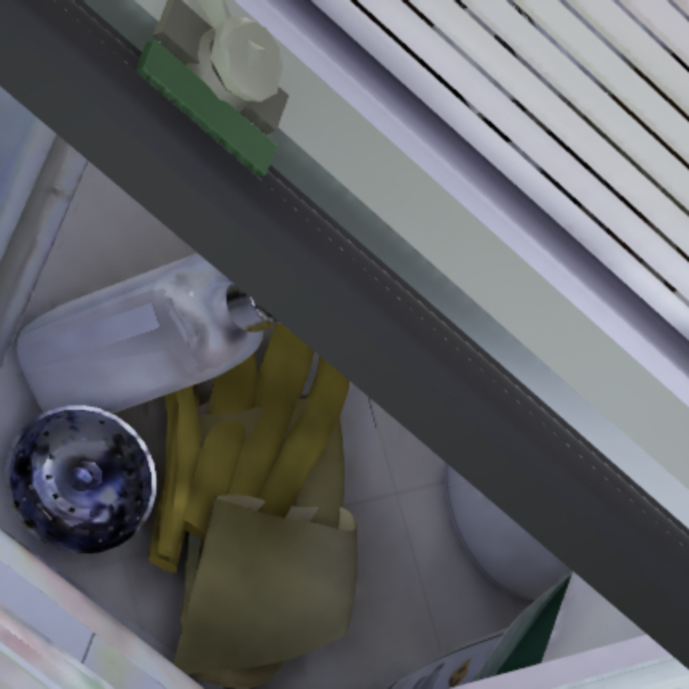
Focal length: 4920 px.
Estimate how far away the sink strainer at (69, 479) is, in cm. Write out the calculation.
Real span ≈ 8.2 cm
Edges: (4, 479), (156, 479)
Apparent span = 156 - 4 = 152 px
Depth = focal length * real span / apparent span = 4920 * 8.2 / 152 = 265.4 cm
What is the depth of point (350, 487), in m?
2.83
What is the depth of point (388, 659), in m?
2.82
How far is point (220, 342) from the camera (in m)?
2.60
